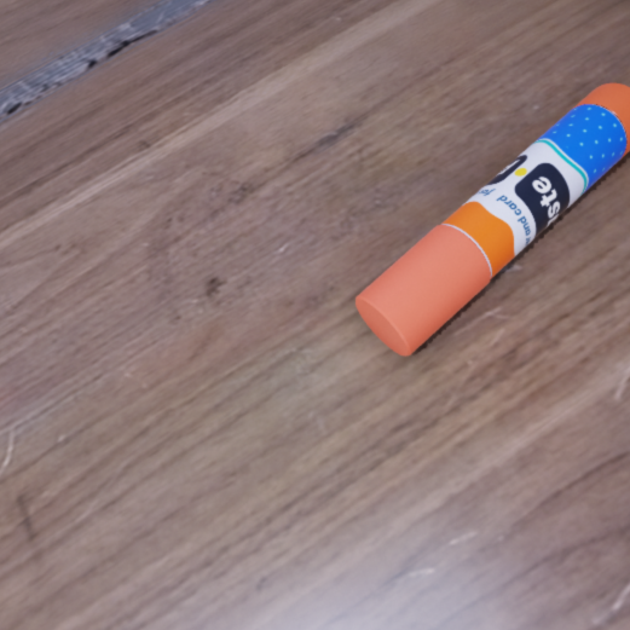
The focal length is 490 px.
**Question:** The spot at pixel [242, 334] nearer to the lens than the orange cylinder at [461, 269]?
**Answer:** Nope.

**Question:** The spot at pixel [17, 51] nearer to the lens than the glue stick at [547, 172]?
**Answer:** Nope.

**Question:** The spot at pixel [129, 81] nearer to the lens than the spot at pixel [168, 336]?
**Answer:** Nope.

